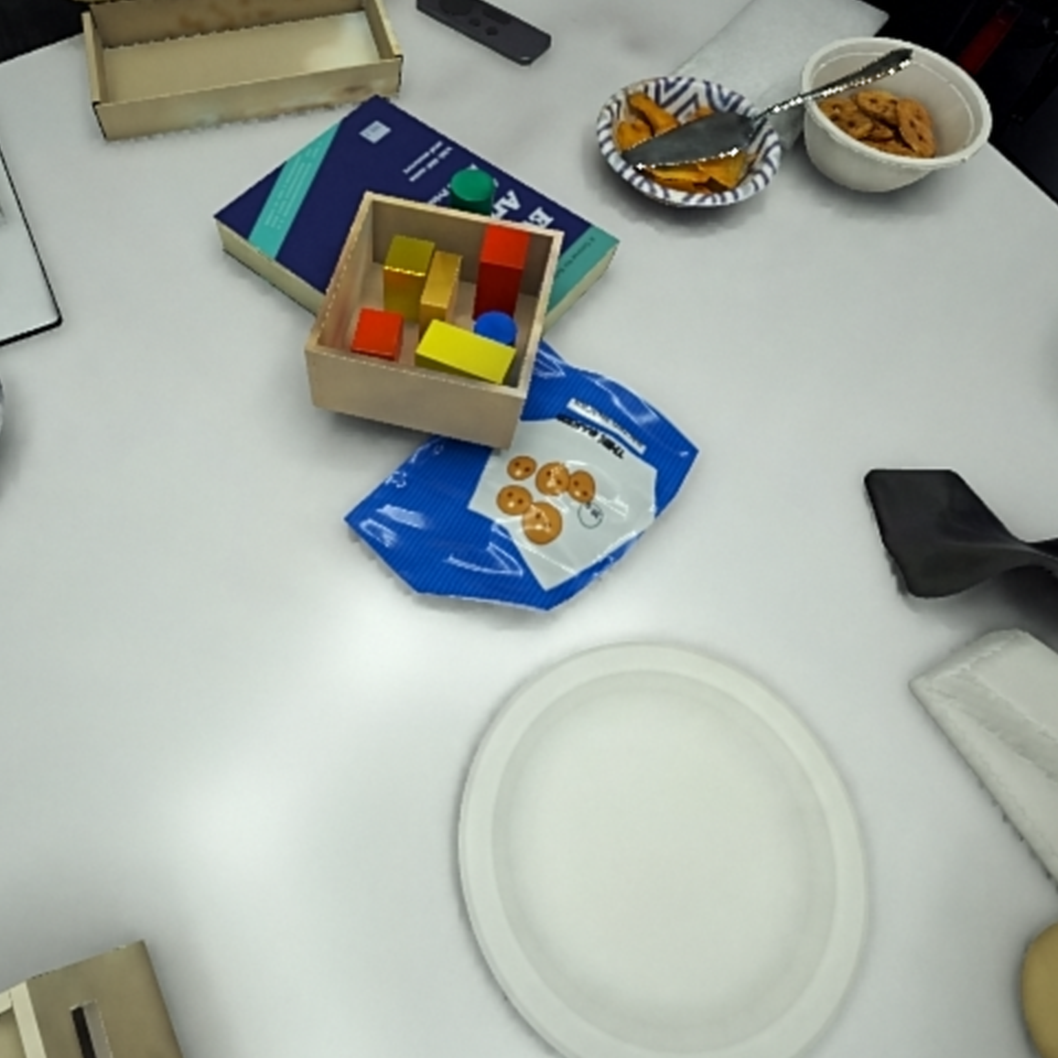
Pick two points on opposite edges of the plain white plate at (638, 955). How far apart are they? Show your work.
Actual size ≈ 22.0 cm
Edge pixels: (486, 958), (841, 780)
Size in the image = √((841 - 486)² + (958 - 780)²) = 397 px
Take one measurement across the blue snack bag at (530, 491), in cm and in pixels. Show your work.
Actual size ≈ 19.7 cm
Edge pixels: (421, 592), (637, 394)
Size in the image = √((637 - 421)² + (592 - 394)²) = 293 px
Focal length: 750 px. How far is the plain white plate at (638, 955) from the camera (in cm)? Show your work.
Depth = focal length × actual size / size in the image = 750 × 22.0 / 397 = 41.6 cm
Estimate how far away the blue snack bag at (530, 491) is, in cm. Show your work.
Depth = focal length × actual size / size in the image = 750 × 19.7 / 293 = 50.4 cm
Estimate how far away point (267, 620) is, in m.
0.47
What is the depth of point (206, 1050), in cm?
37.2
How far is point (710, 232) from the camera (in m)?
0.62
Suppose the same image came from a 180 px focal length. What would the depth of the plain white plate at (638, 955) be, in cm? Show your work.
Depth = focal length × actual size / size in the image = 180 × 22.0 / 397 = 10.0 cm
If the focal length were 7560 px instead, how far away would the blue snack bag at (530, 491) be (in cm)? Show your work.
Depth = focal length × actual size / size in the image = 7560 × 19.7 / 293 = 508.3 cm
